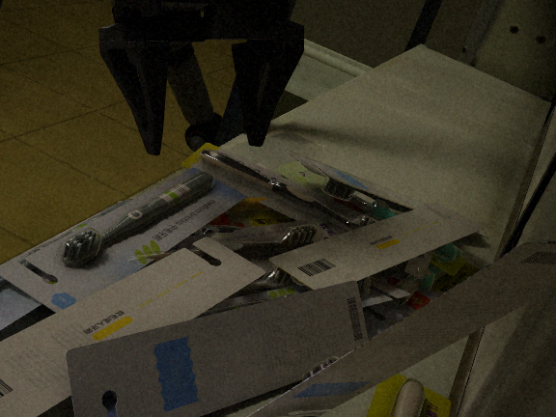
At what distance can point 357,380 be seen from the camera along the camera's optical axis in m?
0.40

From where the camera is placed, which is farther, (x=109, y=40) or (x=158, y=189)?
(x=158, y=189)

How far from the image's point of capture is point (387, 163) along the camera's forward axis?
2.995ft

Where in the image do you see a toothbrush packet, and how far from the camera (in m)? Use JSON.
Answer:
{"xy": [82, 251], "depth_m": 0.493}

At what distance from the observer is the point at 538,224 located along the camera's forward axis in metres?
0.63

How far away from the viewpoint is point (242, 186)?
0.69 metres

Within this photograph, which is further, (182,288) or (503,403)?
(182,288)

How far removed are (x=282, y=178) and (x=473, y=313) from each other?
0.40m

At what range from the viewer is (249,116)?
1.807 ft

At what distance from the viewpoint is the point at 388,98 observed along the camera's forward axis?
116.1 centimetres

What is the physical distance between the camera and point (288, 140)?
0.87m

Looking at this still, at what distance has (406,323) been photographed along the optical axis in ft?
1.08

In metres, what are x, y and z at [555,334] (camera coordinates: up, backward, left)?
(-0.054, -0.328, -0.119)

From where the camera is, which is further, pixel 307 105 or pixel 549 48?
pixel 549 48

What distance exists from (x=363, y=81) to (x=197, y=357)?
2.717 feet

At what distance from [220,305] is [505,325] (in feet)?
0.63

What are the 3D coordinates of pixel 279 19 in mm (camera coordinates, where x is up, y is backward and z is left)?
(126, -512, -1)

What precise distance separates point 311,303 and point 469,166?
555 mm
